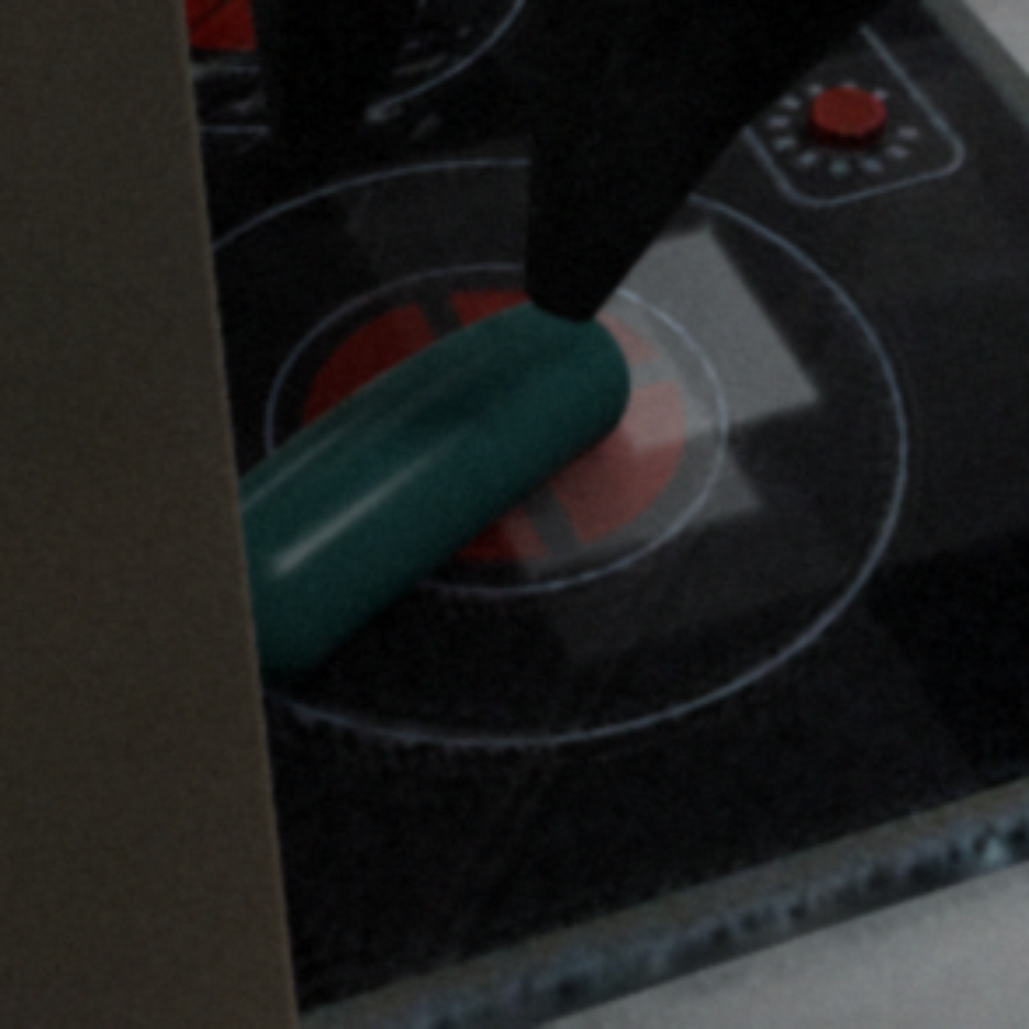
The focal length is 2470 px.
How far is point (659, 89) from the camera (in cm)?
26.4
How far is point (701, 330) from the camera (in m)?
0.34
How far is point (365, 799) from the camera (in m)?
0.28
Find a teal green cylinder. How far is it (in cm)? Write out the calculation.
Position in the image: (404, 474)
Edge pixels: (346, 396), (463, 545)
Size in the image = √((463 - 346)² + (545 - 396)²) = 189 px
Actual size ≈ 2.3 cm
Distance = focal length × actual size / size in the image = 2470 × 2.3 / 189 = 30.1 cm
